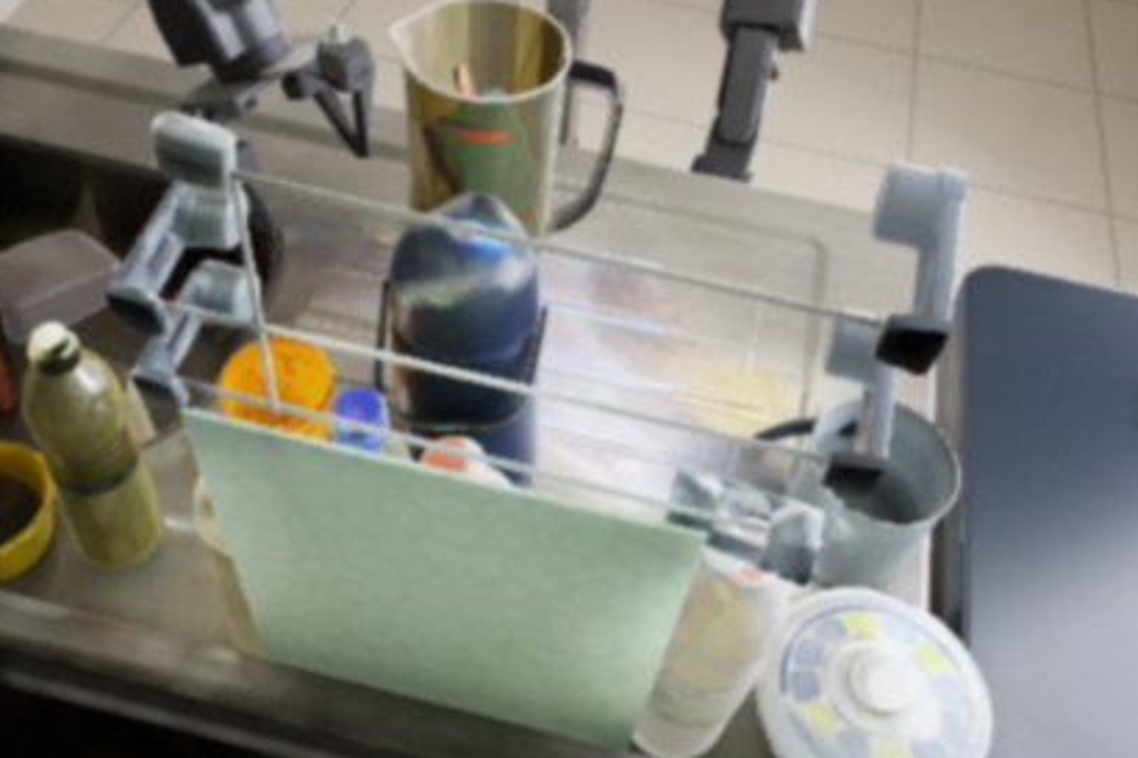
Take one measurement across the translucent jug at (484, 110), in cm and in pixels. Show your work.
Physical span ≈ 17.9 cm
Endpoints: (405, 92), (616, 141)
Span in pixels = √((616 − 405)² + (141 − 92)²) = 217 px
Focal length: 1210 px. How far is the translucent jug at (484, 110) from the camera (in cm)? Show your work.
Depth = focal length × physical span ÷ span in pixels = 1210 × 17.9 ÷ 217 = 99.8 cm
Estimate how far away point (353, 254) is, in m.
1.139
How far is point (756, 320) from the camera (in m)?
1.130
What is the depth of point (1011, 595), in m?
0.938
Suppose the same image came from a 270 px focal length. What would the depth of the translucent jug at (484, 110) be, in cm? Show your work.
Depth = focal length × physical span ÷ span in pixels = 270 × 17.9 ÷ 217 = 22.3 cm
